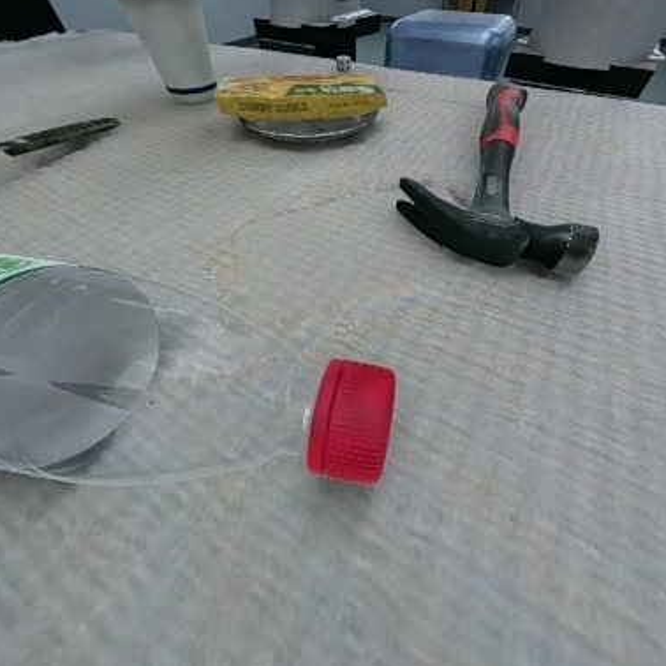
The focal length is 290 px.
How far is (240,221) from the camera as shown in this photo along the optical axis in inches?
7.74

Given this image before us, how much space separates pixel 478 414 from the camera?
0.111 m

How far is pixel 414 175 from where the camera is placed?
221 millimetres

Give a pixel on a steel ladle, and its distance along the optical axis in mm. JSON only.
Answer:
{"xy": [44, 136], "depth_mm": 253}

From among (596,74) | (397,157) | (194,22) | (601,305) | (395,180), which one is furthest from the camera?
(596,74)

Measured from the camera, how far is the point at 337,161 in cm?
24.1

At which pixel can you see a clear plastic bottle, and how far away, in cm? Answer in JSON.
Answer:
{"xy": [122, 413], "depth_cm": 6.7}

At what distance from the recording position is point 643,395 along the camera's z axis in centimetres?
10.8

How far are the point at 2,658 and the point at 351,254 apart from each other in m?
0.185

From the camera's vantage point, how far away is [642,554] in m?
0.082

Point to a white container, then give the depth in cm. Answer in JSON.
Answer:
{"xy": [166, 37], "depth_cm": 28.4}

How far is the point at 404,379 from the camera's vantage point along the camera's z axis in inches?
4.80

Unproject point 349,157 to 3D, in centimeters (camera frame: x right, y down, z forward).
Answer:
(1.8, -15.6, 24.3)

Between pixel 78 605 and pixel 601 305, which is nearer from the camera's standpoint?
pixel 78 605

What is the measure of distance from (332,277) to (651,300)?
0.172 meters

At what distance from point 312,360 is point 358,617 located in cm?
8.4

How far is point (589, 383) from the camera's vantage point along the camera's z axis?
0.114 meters

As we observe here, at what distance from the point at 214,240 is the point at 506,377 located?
18.1 cm

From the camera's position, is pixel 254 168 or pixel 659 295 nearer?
pixel 659 295

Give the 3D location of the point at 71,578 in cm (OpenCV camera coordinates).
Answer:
(-7.5, 7.1, 9.5)
